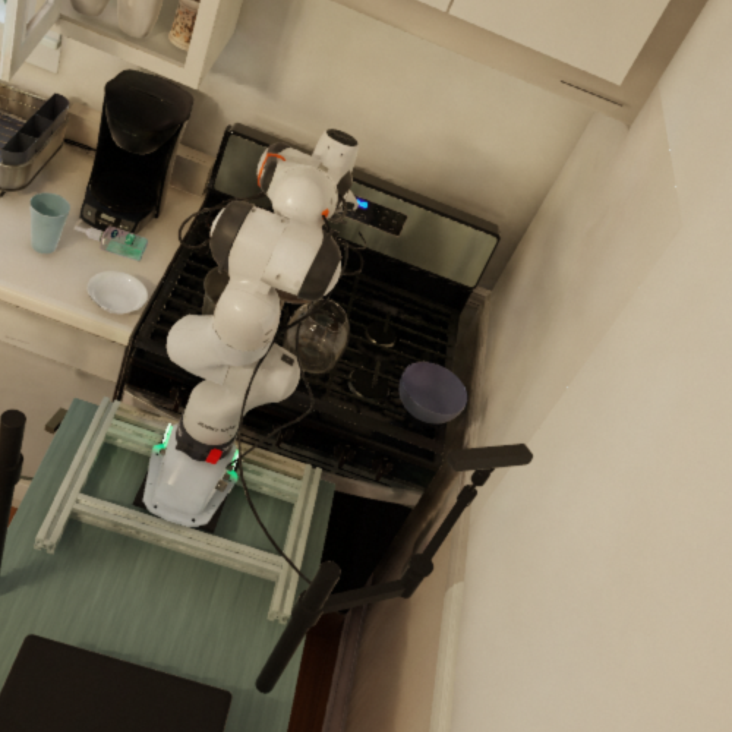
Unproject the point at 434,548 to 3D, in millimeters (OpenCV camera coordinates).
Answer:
(124, 331, 1751)

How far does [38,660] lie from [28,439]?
3.467 ft

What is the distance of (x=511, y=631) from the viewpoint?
1654 millimetres

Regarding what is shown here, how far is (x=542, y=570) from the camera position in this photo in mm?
1617

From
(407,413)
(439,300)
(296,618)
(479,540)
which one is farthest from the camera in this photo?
(439,300)

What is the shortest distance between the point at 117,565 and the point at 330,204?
823 millimetres

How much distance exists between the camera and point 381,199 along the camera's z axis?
2484 mm

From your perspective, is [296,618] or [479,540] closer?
[296,618]

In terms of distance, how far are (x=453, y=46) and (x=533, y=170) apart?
23.65 inches

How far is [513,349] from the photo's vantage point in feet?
7.59

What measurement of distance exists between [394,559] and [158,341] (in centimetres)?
94.6

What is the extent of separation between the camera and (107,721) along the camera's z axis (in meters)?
1.56

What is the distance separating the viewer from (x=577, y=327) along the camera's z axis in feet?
6.22

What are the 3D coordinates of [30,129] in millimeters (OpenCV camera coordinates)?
(-836, -589, 2408)

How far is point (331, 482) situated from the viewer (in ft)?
7.55

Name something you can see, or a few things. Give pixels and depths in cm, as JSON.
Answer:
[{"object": "black coffee machine", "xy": [151, 142], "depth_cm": 230.9}, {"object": "white dish", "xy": [109, 296], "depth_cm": 227.7}]

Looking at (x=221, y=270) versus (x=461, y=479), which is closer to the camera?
(x=221, y=270)

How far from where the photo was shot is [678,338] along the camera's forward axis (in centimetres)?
141.7
